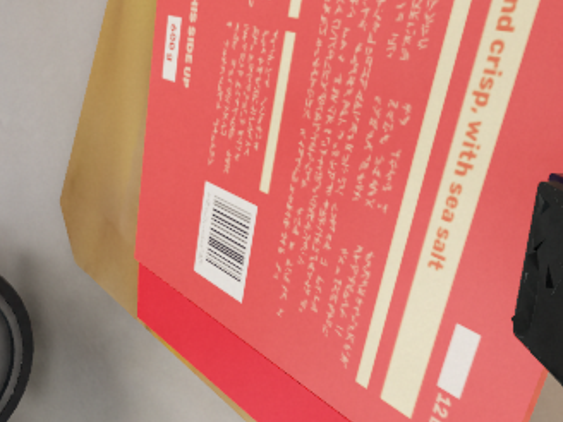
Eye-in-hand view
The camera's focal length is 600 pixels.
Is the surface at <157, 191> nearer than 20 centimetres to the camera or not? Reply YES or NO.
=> NO
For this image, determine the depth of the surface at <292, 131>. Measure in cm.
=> Approx. 24.5 centimetres
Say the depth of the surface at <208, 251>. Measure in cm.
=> Approx. 29.4 centimetres
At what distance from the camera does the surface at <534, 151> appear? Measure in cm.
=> Approx. 17.9 centimetres
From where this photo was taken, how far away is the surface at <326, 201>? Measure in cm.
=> Approx. 23.6 centimetres
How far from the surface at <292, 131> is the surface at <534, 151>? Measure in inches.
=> Approx. 3.8 inches
